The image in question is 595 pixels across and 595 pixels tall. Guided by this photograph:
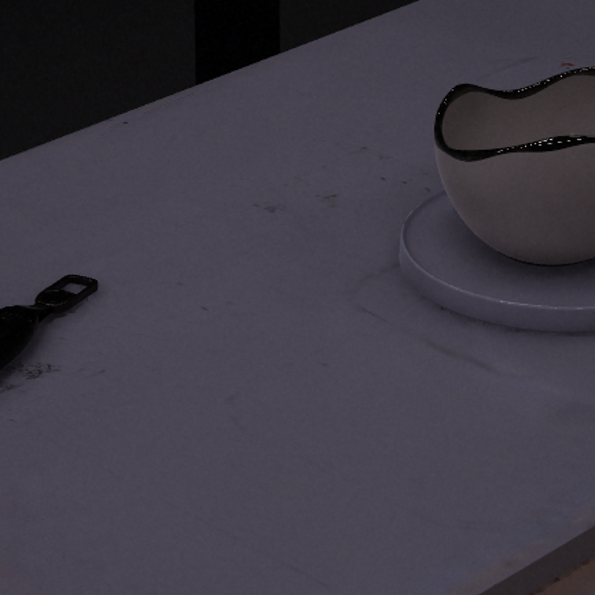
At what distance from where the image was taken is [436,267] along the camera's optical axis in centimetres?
142.1

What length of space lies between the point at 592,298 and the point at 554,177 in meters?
0.073

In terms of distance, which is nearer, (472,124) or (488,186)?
(488,186)

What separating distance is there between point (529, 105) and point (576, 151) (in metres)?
0.131

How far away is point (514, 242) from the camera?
1393mm

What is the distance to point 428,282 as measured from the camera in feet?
4.625

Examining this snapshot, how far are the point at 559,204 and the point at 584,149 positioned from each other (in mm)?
32

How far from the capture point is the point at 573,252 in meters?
1.396

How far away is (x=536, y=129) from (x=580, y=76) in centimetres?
4.0

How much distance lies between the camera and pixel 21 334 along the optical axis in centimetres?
135.1

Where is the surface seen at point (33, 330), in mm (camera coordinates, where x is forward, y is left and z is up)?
(1364, 137, -17)

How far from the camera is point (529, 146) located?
135.4 centimetres

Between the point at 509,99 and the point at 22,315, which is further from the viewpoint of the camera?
the point at 509,99

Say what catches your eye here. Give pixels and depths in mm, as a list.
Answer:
- cream bowl [540,162]: 1356 mm

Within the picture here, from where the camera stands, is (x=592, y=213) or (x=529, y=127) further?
(x=529, y=127)

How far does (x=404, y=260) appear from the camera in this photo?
1.434 metres

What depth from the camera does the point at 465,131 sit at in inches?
57.65

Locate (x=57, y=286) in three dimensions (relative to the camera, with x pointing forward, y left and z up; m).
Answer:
(1.419, 0.130, 0.006)
